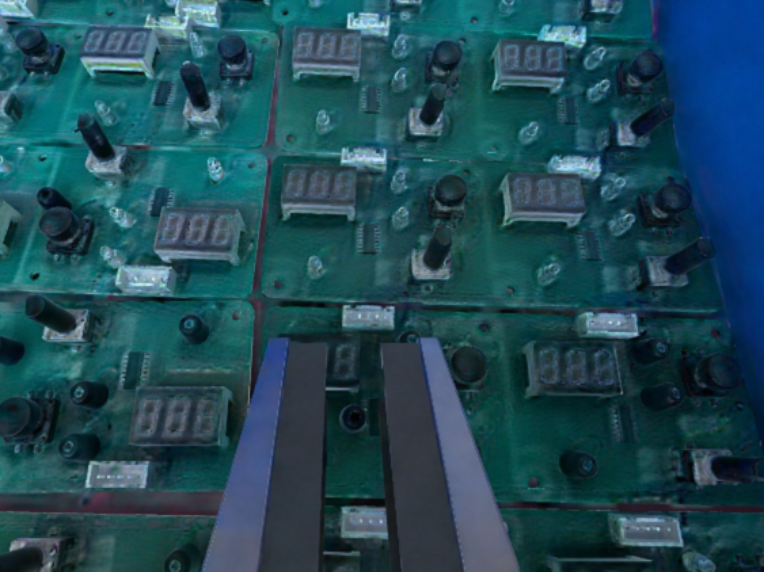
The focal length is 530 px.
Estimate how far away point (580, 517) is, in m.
0.14
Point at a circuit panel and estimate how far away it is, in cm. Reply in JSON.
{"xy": [521, 236], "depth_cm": 16.7}
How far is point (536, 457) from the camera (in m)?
0.14
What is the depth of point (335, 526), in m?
0.14
